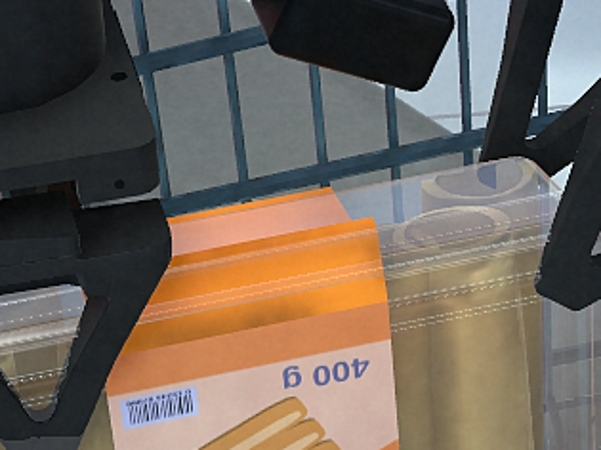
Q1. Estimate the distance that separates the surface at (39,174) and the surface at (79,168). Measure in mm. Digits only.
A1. 9

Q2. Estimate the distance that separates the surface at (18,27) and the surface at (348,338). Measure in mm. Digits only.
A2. 123

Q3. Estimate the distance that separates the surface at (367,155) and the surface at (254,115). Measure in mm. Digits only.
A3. 602

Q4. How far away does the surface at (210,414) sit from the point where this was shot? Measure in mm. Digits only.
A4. 775

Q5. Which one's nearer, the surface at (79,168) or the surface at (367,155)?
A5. surface at (79,168)

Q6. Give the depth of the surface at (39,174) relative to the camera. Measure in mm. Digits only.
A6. 702

